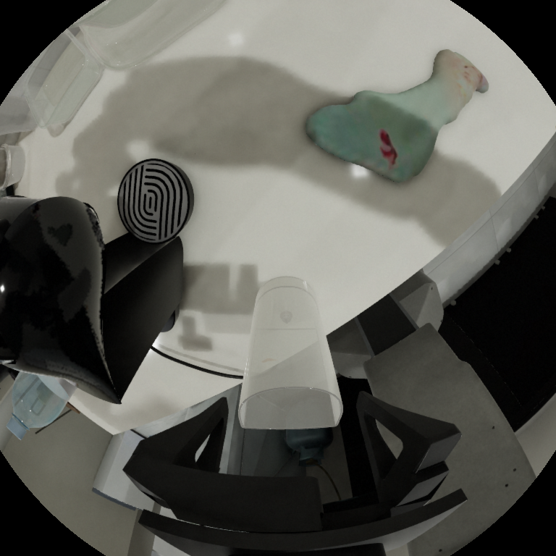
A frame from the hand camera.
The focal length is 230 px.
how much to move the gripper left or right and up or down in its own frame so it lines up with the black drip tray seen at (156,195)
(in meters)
0.169 meters left and 0.166 meters up.

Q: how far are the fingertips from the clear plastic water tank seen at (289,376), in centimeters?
2.3 centimeters.

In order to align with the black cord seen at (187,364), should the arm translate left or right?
Left.

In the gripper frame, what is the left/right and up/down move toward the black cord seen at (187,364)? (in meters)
0.164 meters left and 0.103 meters down.

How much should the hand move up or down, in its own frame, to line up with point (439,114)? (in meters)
0.273 meters up.

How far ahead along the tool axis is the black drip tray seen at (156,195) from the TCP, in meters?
0.152 meters.

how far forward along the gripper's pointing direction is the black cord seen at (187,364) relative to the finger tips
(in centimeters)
19.5 centimeters.

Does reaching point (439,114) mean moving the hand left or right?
Right.

